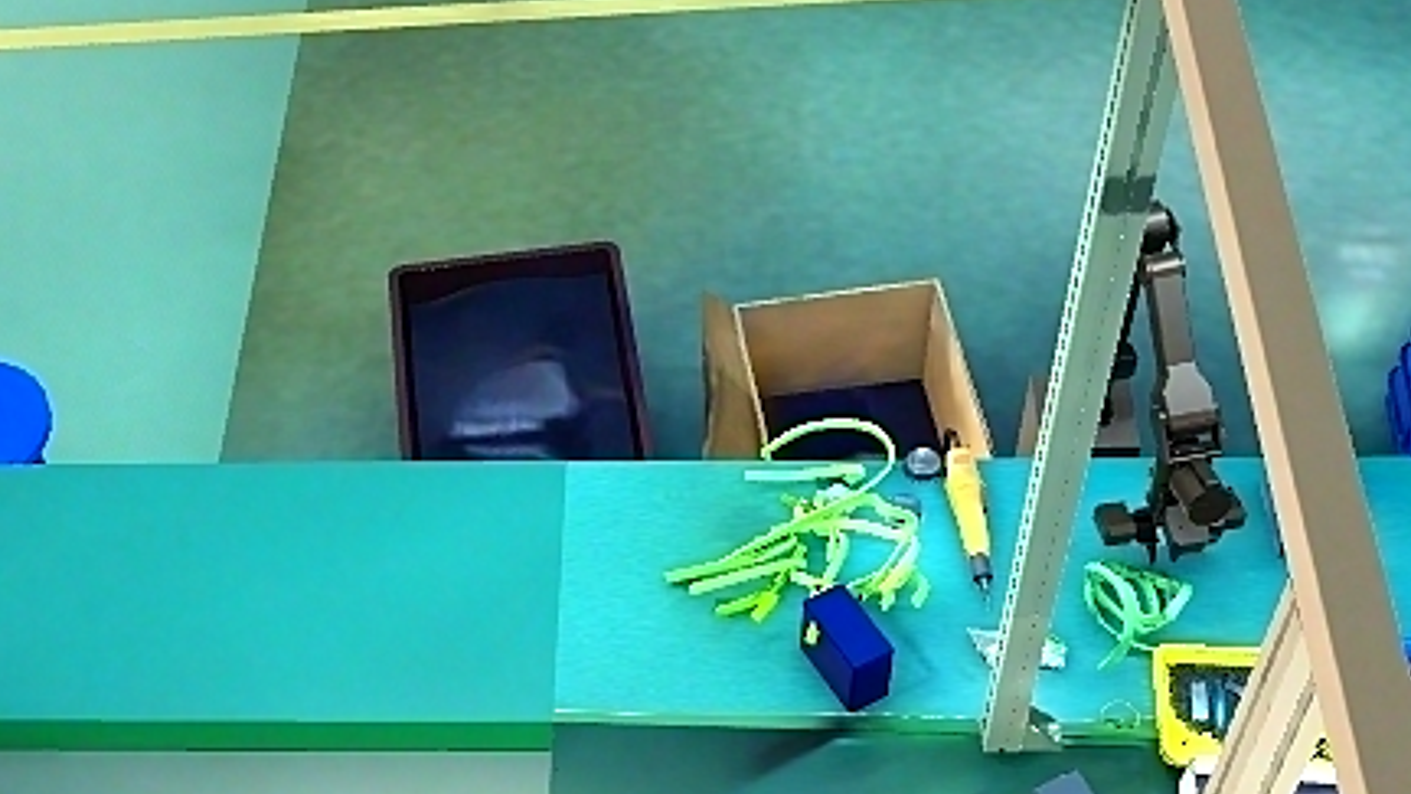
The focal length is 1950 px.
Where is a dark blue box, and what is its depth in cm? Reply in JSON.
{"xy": [857, 681], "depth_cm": 246.1}
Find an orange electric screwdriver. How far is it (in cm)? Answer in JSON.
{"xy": [961, 459], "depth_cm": 271.6}
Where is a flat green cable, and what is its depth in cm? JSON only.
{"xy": [1148, 579], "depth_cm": 259.6}
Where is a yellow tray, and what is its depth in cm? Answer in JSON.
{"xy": [1180, 753], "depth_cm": 245.7}
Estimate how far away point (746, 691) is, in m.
2.553
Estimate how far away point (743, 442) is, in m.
3.178
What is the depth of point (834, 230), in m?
4.071
